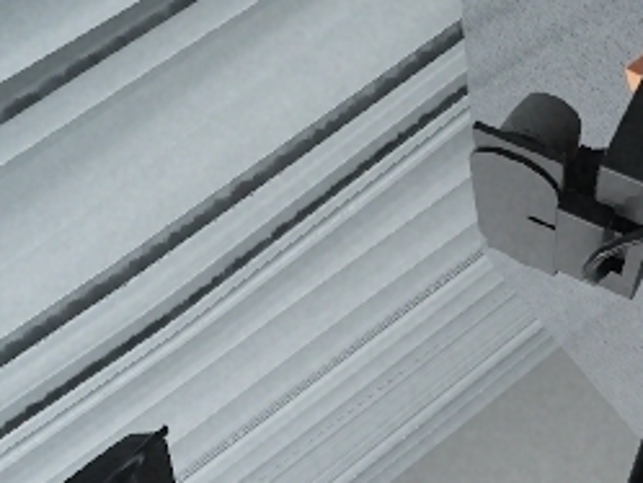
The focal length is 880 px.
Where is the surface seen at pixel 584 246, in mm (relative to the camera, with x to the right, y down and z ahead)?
(78, 2, 253)

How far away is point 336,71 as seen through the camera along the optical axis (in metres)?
0.853

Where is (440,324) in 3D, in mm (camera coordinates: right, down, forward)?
(235, 161, 1736)

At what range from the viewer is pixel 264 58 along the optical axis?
2.550 ft

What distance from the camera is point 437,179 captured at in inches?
47.24

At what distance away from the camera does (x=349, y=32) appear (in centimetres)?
81.8

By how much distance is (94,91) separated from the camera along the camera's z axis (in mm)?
704

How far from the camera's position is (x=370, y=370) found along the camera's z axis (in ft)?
5.637

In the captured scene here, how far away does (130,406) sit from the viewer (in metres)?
1.203

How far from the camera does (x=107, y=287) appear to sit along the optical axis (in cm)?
96.8

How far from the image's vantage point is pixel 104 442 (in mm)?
1290

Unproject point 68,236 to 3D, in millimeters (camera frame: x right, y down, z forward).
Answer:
(-210, -7, 829)
